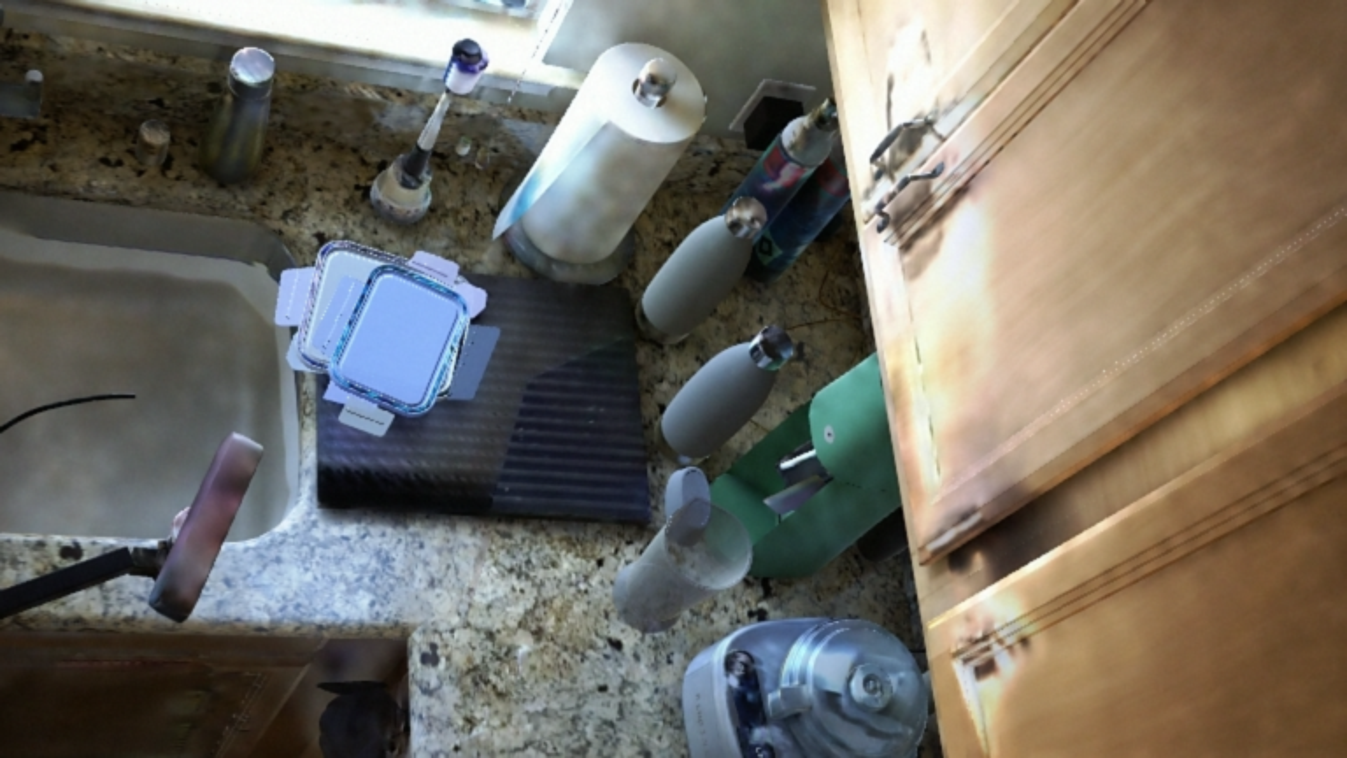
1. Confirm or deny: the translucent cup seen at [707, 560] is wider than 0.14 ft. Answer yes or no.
yes
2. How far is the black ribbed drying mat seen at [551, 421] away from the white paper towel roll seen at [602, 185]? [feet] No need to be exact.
1 ft
